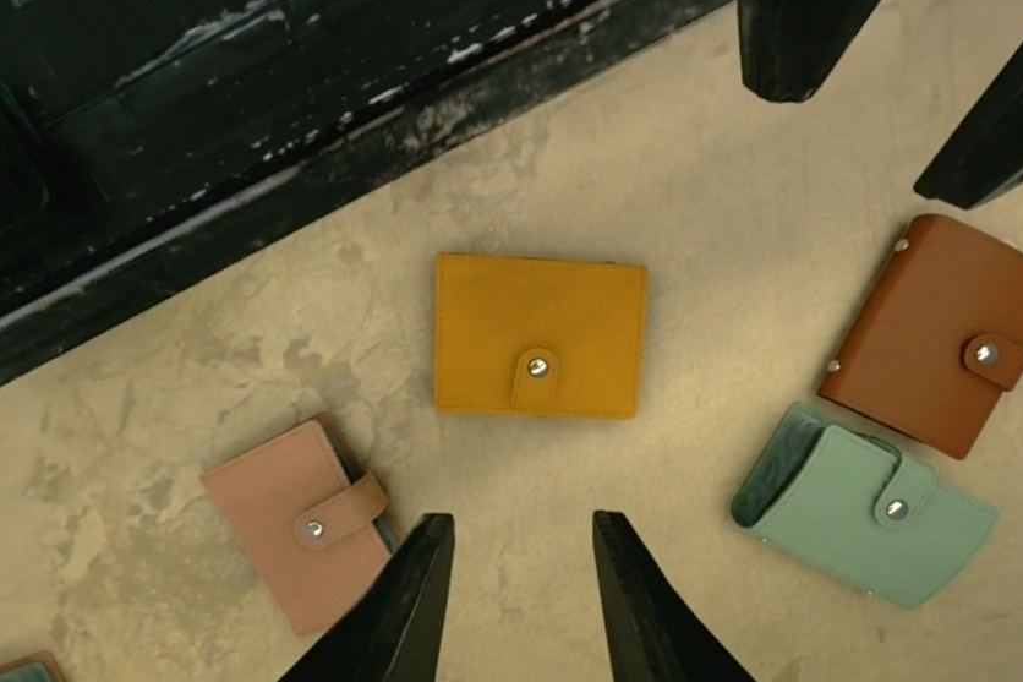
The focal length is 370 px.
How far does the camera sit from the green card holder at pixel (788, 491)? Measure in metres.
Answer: Maybe 0.186 m.
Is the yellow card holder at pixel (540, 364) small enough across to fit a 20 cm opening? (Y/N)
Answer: Y
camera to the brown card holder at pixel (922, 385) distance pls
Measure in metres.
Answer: I'd estimate 0.190 m.
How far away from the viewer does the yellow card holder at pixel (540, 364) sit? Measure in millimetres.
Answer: 181 mm, roughly.
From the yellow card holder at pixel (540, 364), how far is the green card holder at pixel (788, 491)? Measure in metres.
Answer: Best guess: 0.141 m.
